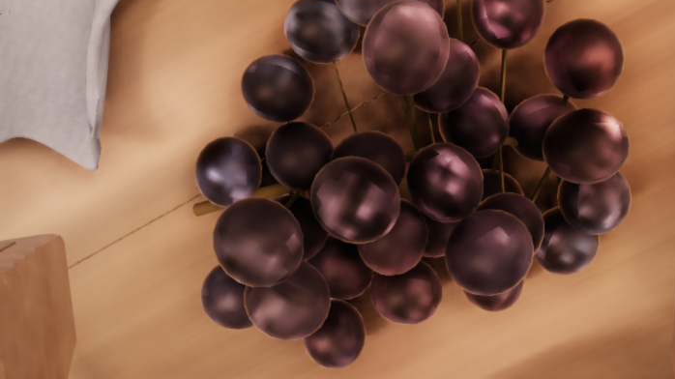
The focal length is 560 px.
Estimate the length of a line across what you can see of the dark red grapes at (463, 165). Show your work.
Physical size: about 10.7 cm
Edges: (195, 165), (622, 165)
Size in the image = 622 - 195 = 427 px
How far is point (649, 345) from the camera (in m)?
0.18
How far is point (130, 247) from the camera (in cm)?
17.3
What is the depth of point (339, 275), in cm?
15.1
